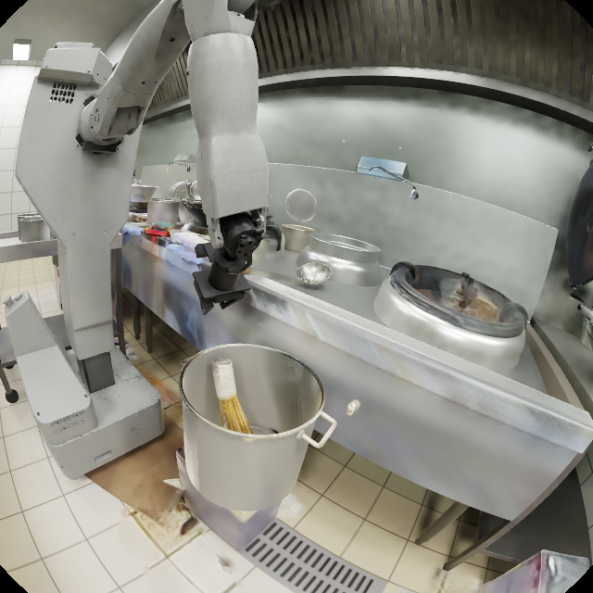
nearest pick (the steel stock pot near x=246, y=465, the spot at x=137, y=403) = the steel stock pot near x=246, y=465
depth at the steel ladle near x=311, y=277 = 101 centimetres
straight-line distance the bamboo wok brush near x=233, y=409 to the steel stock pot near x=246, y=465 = 20 centimetres
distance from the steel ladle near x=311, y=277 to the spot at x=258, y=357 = 42 centimetres
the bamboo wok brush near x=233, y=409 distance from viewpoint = 62 centimetres
